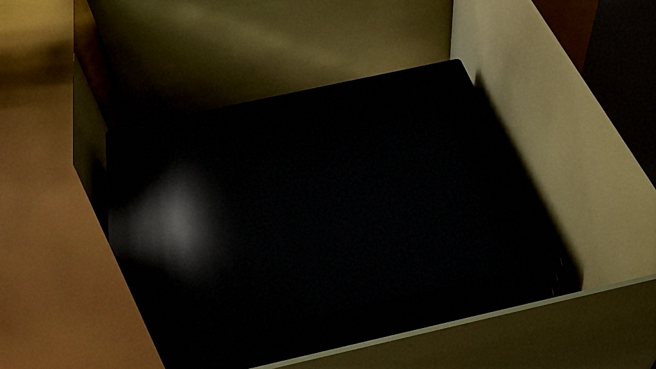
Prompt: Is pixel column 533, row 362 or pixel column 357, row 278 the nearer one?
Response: pixel column 533, row 362

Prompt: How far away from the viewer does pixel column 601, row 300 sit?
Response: 542 mm

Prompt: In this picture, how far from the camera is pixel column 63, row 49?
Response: 749 mm

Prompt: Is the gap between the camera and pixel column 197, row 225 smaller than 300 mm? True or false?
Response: false

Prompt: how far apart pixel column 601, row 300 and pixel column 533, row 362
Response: 89 mm

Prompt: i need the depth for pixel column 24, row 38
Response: 757 mm

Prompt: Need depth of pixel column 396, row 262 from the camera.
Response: 748 mm

